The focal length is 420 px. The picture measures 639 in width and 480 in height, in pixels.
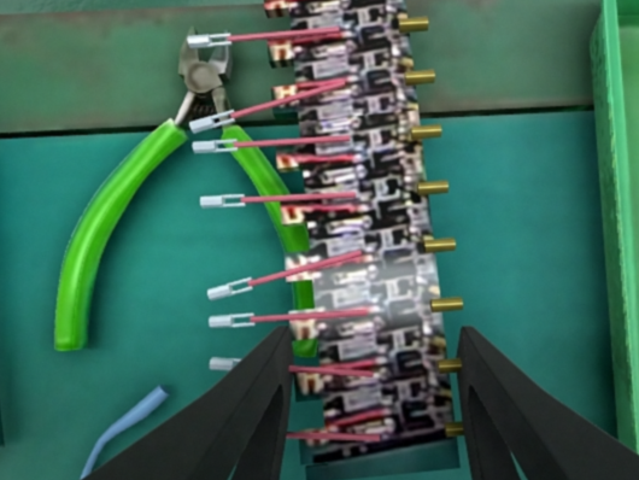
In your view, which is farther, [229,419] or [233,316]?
[233,316]

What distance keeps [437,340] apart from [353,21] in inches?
3.71

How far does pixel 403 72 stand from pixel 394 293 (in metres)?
0.063

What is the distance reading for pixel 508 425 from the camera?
67 mm

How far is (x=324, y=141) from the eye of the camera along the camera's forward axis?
4.58 inches

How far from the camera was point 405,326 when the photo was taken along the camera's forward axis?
10.7 cm

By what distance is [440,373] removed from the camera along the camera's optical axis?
101 millimetres

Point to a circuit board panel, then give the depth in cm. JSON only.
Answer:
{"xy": [355, 212], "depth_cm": 11.5}

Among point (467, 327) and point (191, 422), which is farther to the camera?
point (467, 327)

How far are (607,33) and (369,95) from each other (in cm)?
8.0

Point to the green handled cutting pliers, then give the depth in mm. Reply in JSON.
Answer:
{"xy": [69, 338], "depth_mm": 149}

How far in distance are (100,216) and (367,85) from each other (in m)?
0.099

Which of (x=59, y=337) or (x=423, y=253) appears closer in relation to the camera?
(x=423, y=253)

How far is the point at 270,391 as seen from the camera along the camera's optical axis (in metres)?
0.088

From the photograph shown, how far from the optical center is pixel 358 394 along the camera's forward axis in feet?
0.348

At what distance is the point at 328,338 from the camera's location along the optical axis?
110 millimetres

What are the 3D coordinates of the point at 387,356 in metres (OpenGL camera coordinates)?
(0.018, -0.031, -0.107)

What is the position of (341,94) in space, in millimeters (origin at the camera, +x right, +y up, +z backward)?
(7, 41, -122)

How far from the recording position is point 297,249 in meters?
0.143
